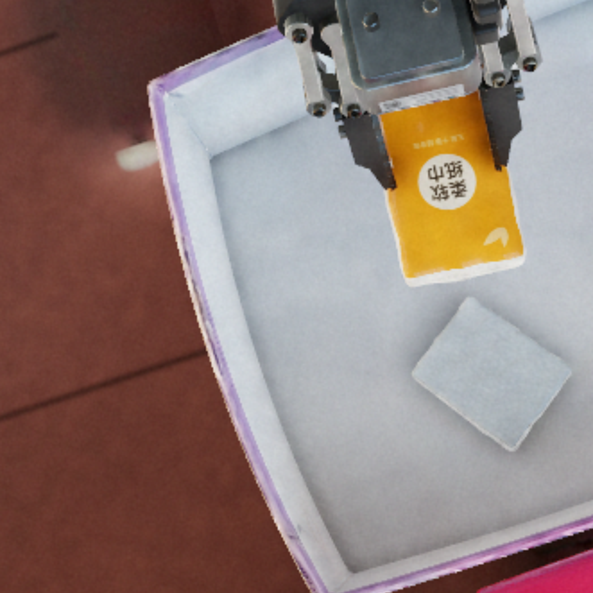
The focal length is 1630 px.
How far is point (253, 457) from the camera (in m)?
0.671
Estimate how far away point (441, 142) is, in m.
0.660
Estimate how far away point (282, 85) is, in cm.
77.8
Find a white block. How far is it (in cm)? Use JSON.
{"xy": [504, 409], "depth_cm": 74.5}
